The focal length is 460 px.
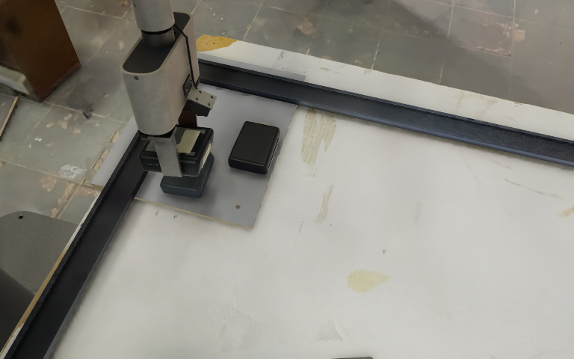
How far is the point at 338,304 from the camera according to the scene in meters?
0.64

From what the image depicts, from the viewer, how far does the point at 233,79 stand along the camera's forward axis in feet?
2.78

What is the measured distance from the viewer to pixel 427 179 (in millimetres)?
763

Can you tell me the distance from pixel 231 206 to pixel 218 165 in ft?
0.27

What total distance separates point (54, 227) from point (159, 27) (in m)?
0.89

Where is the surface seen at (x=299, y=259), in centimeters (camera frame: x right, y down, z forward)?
(1.8, 11.8, 67.7)

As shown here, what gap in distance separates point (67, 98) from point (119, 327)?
5.279 feet

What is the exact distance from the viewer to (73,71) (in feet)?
6.64

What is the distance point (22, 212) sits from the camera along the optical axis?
4.003 ft

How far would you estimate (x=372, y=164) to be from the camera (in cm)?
77.7

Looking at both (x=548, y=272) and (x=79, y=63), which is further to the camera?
(x=79, y=63)

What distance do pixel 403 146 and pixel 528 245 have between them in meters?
0.25

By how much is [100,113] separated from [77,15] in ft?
2.23

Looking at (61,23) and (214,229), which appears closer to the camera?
(214,229)

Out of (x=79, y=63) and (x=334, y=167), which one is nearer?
(x=334, y=167)

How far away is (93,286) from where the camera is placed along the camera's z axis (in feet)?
2.12

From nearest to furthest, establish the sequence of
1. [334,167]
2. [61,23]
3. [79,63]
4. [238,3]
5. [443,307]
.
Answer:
[443,307] < [334,167] < [61,23] < [79,63] < [238,3]

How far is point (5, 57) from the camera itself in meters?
1.74

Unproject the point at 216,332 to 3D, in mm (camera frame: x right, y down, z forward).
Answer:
(-95, 205, 615)

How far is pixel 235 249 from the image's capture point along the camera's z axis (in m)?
0.68

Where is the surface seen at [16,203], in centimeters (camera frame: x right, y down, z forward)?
(-98.1, 8.8, 166.4)

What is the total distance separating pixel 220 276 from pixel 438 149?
0.43 m

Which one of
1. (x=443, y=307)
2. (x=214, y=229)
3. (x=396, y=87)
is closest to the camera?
(x=443, y=307)
